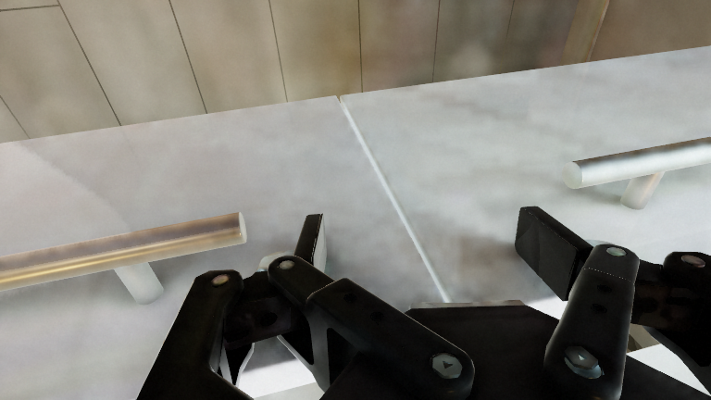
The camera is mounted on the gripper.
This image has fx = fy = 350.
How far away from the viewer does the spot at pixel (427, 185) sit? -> 19.9 cm
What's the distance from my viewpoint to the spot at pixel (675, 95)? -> 27.8 cm
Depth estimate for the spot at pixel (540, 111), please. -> 26.8 cm
